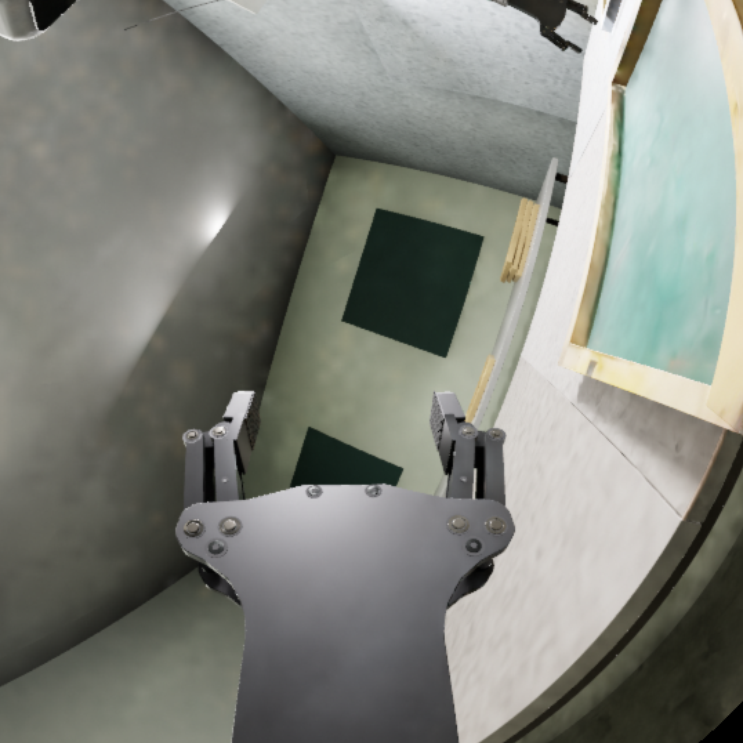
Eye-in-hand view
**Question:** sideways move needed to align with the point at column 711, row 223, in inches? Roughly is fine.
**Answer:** 10 to the right

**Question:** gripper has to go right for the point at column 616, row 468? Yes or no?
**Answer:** yes

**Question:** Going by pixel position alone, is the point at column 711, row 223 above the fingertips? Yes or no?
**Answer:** yes

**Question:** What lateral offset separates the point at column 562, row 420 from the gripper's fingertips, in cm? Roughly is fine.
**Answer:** 30 to the right

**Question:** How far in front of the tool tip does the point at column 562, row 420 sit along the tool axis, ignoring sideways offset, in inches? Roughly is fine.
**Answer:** 9

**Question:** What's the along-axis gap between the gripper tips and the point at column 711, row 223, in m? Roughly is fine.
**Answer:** 0.05

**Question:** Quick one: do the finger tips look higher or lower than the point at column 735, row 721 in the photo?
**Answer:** higher

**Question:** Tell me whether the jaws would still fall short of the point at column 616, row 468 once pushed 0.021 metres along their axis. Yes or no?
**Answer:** yes

